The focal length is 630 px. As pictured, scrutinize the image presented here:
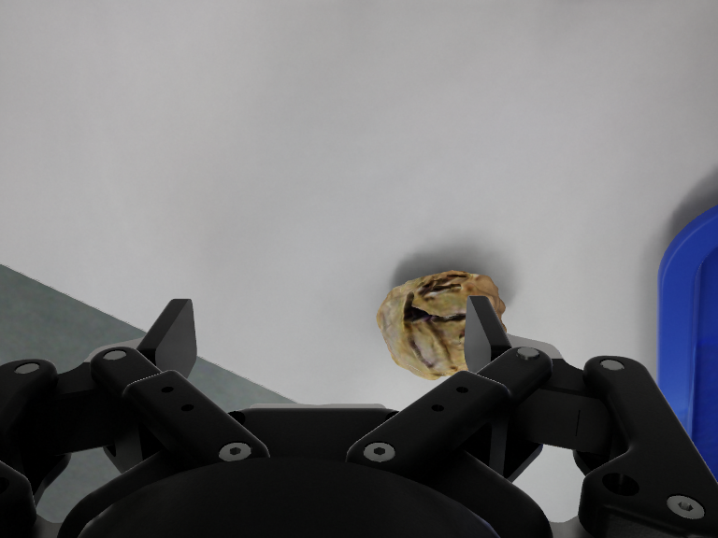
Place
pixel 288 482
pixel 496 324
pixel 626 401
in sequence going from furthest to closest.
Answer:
pixel 496 324 > pixel 626 401 > pixel 288 482

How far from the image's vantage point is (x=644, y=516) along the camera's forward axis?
10.1 centimetres

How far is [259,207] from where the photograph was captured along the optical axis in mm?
392

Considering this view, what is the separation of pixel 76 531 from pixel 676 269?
313mm

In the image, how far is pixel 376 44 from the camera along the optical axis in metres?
0.325

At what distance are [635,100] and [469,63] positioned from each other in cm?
8.5

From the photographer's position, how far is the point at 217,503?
0.070 metres

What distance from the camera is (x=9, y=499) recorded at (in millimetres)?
106

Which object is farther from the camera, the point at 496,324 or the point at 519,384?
the point at 496,324

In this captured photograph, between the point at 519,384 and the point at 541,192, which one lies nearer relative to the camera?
the point at 519,384

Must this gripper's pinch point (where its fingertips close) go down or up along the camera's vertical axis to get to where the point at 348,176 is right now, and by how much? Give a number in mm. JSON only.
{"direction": "up", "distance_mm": 68}

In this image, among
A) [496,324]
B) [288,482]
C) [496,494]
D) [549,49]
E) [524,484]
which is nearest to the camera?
[288,482]

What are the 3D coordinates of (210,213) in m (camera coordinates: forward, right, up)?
(0.401, -0.094, 0.035)

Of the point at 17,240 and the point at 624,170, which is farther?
the point at 17,240

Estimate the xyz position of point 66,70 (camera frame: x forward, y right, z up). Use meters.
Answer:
(0.363, -0.168, 0.114)

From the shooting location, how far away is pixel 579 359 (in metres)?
0.414

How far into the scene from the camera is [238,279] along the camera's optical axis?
1.400 feet

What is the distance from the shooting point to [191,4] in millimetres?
330

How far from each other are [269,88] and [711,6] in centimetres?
22.0

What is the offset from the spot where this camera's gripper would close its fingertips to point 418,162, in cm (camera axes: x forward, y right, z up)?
(14.5, 4.3, 7.4)

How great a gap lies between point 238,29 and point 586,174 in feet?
0.662

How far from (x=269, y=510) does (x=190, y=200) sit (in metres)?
0.350

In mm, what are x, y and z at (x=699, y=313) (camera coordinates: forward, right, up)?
(374, 202, -26)

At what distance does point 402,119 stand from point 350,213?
0.224 ft

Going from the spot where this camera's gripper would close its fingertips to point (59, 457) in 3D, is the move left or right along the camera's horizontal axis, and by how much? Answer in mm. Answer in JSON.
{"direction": "left", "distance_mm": 63}

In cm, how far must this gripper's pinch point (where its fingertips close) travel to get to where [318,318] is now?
22.4

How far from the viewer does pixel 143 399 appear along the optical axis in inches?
5.02
